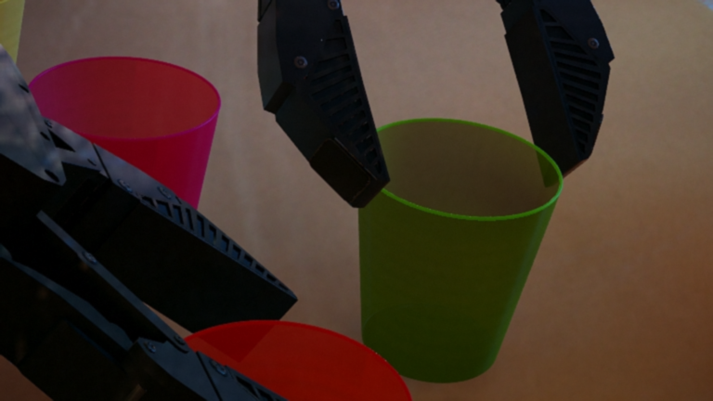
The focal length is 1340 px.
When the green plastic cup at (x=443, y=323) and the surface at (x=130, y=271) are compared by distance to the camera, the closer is the surface at (x=130, y=271).
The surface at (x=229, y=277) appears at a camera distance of 15.5 in.
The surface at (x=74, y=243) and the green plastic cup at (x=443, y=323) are 8.6 in apart.
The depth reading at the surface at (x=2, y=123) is 10.8 in.
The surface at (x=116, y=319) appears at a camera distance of 11.5 in.
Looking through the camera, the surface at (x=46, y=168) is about 10.7 in away.
